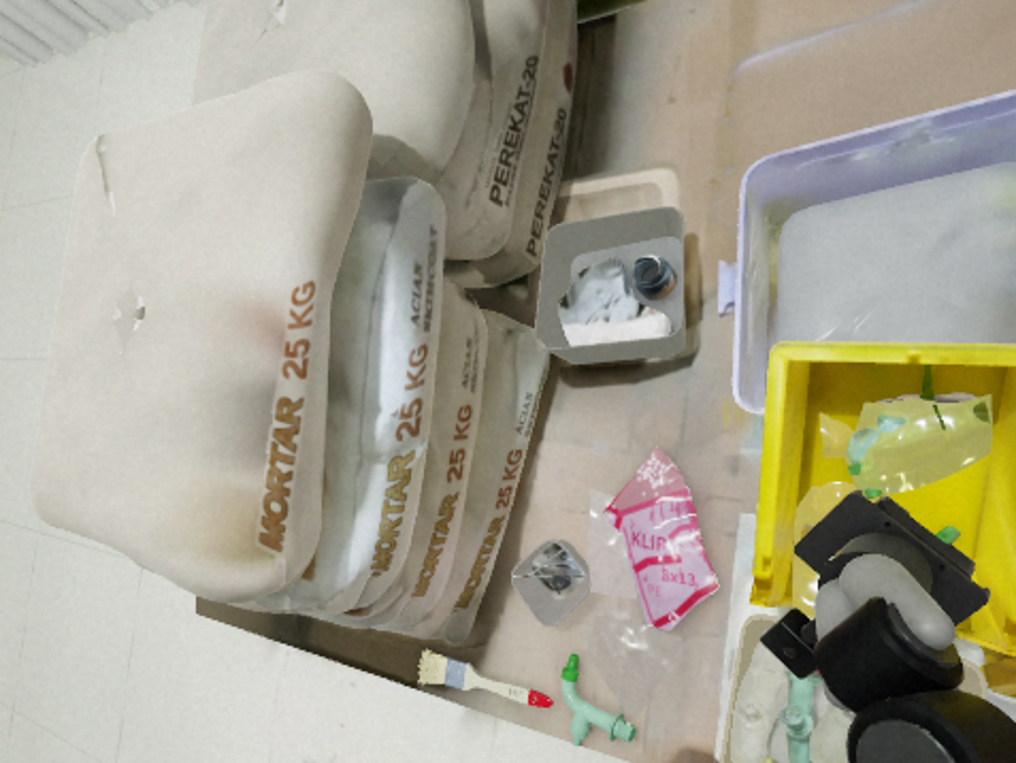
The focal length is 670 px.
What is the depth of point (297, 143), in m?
0.539
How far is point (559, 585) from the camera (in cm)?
85.2
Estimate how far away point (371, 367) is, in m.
0.619
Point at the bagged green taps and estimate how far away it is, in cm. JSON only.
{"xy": [889, 446], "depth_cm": 54.3}
